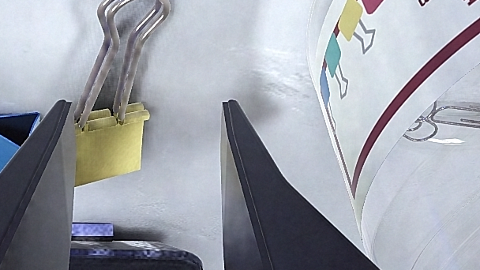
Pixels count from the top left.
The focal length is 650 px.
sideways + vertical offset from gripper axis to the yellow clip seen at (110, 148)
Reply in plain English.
To center the yellow clip seen at (110, 148) on the tool axis, the gripper moves 1.0 cm left and 1.4 cm down.
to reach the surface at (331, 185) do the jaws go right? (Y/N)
Y
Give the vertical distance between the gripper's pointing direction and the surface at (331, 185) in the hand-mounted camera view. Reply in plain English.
The up/down offset of the surface at (331, 185) from the tool axis, in the tool frame, is 4.4 cm down.
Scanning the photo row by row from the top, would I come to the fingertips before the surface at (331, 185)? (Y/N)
Y.
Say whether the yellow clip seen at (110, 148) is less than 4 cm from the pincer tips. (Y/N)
Y
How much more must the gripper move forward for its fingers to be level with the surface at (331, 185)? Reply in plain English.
The forward distance from the fingertips along the gripper's axis to the surface at (331, 185) is 4.8 cm.
